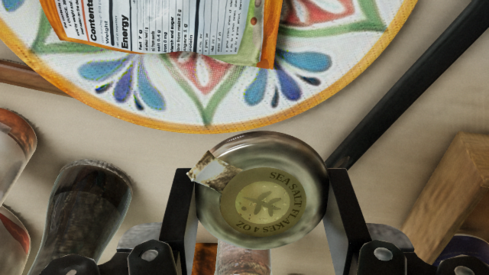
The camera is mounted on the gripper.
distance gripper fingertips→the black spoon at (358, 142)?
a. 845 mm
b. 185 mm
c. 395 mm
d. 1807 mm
b.
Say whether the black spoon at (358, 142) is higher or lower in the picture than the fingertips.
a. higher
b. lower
a.
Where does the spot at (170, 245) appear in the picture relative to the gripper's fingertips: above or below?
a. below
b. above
a.
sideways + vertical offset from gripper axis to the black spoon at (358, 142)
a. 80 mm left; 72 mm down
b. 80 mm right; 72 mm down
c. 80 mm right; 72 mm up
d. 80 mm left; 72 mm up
b.
